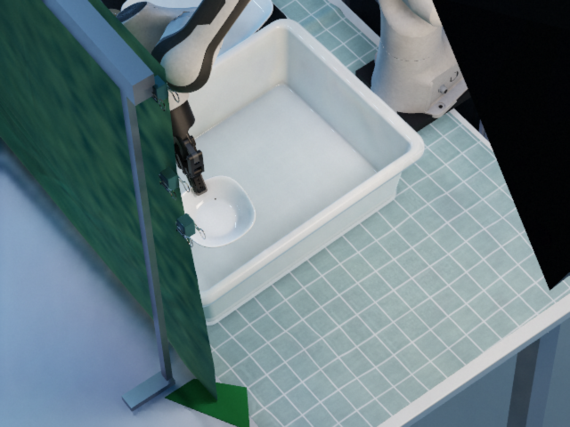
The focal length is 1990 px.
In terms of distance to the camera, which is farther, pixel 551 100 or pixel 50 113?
pixel 50 113

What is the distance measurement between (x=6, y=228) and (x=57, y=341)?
261mm

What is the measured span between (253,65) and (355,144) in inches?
9.42

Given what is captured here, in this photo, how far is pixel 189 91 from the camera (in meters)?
3.225

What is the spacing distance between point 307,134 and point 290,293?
342 millimetres

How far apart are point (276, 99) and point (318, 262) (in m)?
0.369

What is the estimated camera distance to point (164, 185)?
9.563 feet

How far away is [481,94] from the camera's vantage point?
8.791 ft

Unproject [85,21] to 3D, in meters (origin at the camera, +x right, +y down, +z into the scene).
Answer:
(-0.277, -0.266, 2.758)

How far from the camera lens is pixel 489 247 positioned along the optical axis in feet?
11.641

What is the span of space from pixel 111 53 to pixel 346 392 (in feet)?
2.990

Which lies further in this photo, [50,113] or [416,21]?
[416,21]

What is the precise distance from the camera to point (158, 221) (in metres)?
3.099

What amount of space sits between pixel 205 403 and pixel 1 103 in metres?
0.653

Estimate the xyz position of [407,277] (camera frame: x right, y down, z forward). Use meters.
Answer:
(0.216, 0.114, 3.516)

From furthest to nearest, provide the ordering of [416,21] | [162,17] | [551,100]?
[416,21] > [162,17] > [551,100]

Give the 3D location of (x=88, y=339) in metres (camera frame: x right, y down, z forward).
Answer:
(-0.341, 0.219, 3.460)

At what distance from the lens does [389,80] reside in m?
3.655

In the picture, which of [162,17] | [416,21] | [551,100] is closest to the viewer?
[551,100]

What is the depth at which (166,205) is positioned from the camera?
302.5 cm

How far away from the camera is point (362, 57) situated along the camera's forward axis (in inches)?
149.57

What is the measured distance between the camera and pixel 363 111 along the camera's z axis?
3575mm

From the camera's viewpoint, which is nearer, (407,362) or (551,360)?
(407,362)
